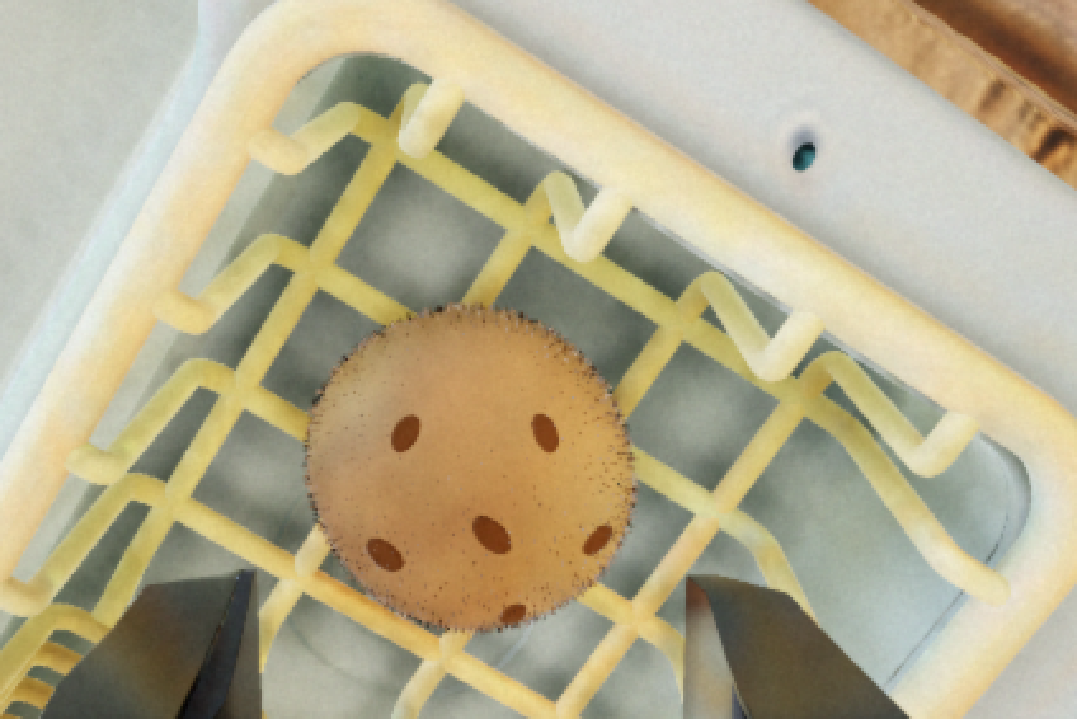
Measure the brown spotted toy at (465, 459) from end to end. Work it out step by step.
True span ≈ 5.2 cm
Opposite edges: (410, 315), (528, 622)
Apparent span = √((528 - 410)² + (622 - 315)²) = 329 px
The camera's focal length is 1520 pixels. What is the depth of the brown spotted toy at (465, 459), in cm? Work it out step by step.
Depth = focal length × true span / apparent span = 1520 × 5.2 / 329 = 24.0 cm
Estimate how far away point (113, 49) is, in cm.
24.7
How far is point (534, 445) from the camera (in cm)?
22.9
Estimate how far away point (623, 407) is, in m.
0.253
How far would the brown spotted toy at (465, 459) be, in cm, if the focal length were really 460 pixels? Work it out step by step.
Depth = focal length × true span / apparent span = 460 × 5.2 / 329 = 7.3 cm
